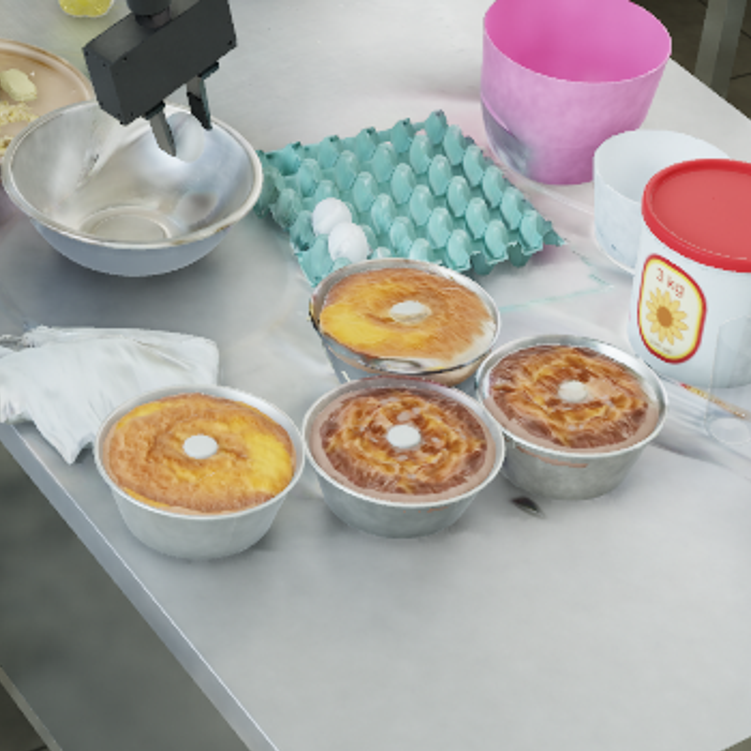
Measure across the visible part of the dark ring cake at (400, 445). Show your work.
Real size: about 18.1 cm
Opposite edges: (308, 445), (495, 445)
Apparent size = 495 - 308 = 187 px
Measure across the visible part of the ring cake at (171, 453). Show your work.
Real size: about 18.0 cm
Opposite edges: (102, 453), (295, 453)
Apparent size = 295 - 102 = 193 px
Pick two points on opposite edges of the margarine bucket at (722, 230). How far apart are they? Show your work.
Real size: about 25.2 cm
Opposite edges: (678, 381), (750, 163)
Apparent size = sqrt((750 - 678)^2 + (381 - 163)^2) = 230 px
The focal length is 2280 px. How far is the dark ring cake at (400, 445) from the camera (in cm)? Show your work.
Depth = focal length * real size / apparent size = 2280 * 18.1 / 187 = 220.7 cm
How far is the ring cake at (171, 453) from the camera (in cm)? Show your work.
Depth = focal length * real size / apparent size = 2280 * 18.0 / 193 = 212.6 cm
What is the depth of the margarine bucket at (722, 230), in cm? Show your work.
Depth = focal length * real size / apparent size = 2280 * 25.2 / 230 = 249.8 cm
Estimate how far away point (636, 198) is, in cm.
270.6
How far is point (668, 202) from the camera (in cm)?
240.9
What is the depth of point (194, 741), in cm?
280.3
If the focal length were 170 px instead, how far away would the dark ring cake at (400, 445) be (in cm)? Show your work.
Depth = focal length * real size / apparent size = 170 * 18.1 / 187 = 16.5 cm
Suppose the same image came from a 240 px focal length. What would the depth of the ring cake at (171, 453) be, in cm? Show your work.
Depth = focal length * real size / apparent size = 240 * 18.0 / 193 = 22.4 cm
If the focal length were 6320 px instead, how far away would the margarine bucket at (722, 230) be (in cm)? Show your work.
Depth = focal length * real size / apparent size = 6320 * 25.2 / 230 = 692.5 cm
